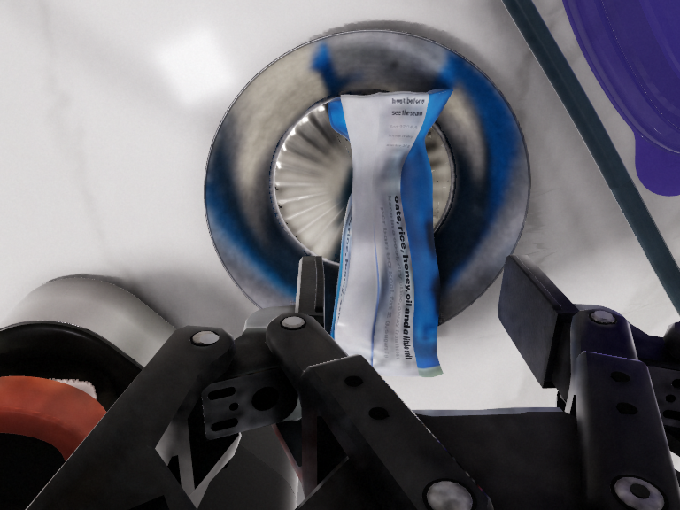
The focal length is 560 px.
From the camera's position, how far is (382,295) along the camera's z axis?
237mm

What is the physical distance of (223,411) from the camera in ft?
0.381

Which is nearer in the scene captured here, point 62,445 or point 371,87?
point 62,445

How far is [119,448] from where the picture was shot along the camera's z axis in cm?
8.6

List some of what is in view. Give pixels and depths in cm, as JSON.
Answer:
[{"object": "candy bar", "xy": [391, 160], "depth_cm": 22.6}, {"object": "cable", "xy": [555, 60], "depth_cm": 20.2}]

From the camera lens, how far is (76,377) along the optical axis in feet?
0.737

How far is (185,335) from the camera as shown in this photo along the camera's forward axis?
0.117 m

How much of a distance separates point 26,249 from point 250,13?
0.149 metres

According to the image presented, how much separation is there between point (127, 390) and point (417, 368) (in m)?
0.174

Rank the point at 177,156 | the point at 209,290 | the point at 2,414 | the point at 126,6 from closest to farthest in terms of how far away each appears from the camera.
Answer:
the point at 2,414, the point at 126,6, the point at 177,156, the point at 209,290

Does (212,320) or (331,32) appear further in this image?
(212,320)

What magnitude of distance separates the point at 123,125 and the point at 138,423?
0.182 m

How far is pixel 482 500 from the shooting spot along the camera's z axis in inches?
2.85

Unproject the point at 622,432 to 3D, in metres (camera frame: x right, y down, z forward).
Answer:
(0.042, 0.027, 0.085)

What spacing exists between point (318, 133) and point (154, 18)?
8.0cm

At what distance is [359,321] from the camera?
0.233 metres

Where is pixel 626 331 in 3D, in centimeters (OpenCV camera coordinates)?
(6.1, 1.6, 12.0)

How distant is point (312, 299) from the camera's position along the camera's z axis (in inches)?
5.40
